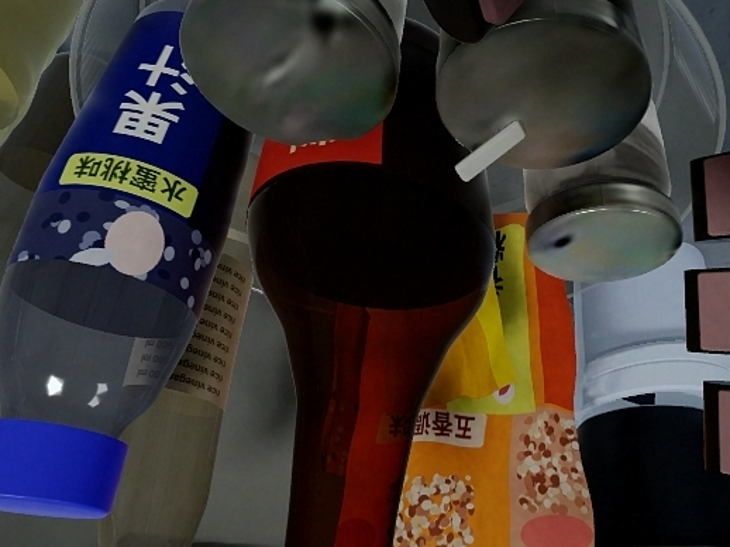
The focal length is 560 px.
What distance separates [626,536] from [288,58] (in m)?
0.31

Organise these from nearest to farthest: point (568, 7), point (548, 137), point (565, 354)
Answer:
1. point (568, 7)
2. point (548, 137)
3. point (565, 354)

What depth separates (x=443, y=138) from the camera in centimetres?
21.1

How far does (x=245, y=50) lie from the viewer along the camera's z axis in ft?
0.56

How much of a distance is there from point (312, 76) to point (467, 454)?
0.21m

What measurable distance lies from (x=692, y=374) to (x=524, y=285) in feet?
0.41

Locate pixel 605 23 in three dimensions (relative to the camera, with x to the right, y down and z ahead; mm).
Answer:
(67, -70, 148)

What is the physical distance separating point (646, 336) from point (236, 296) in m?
0.27

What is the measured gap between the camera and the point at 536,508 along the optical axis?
0.28 meters

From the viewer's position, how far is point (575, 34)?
15.0 cm

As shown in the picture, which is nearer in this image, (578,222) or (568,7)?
(568,7)

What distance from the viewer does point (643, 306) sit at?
1.231 ft

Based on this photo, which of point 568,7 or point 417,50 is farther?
point 417,50

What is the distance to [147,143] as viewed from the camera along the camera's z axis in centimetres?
20.0

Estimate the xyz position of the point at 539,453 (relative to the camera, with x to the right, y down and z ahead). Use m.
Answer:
(0.091, 0.094, 0.287)

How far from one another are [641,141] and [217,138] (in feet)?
0.58

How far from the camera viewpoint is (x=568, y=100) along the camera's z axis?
0.17 m

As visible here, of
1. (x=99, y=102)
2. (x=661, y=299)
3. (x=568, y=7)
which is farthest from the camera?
(x=661, y=299)

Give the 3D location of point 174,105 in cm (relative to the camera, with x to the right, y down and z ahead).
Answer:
(-6.9, -6.2, 21.1)

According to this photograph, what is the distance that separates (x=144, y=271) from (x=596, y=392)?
0.31m

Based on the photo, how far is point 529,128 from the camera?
185mm

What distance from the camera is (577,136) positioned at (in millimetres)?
185

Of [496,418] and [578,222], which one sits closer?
[578,222]
